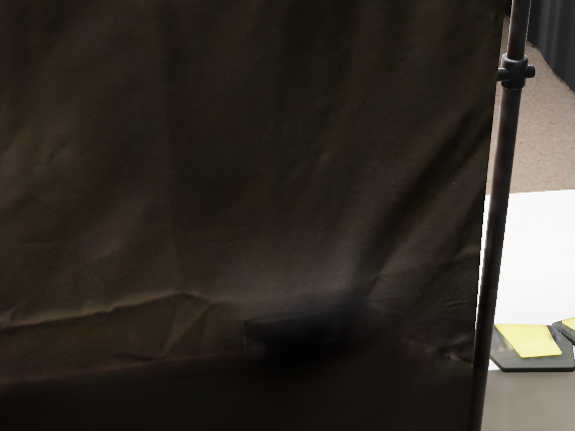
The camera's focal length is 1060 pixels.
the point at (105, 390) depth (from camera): 4.0 ft
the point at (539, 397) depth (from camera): 6.6 ft
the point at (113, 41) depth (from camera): 3.3 ft
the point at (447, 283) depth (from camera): 4.1 ft
